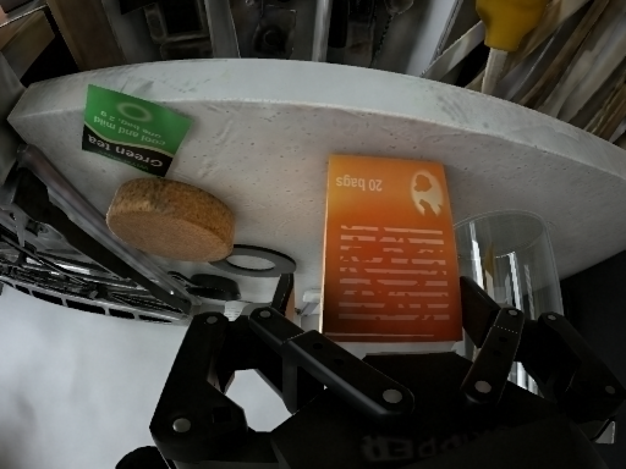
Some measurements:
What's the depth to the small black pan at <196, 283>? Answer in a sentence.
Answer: I'd estimate 42.9cm.
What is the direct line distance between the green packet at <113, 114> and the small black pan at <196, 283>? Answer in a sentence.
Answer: The distance is about 32.4cm.
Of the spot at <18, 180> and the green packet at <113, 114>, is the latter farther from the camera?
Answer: no
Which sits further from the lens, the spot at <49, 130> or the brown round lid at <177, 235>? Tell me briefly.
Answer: The brown round lid at <177, 235>, by depth.
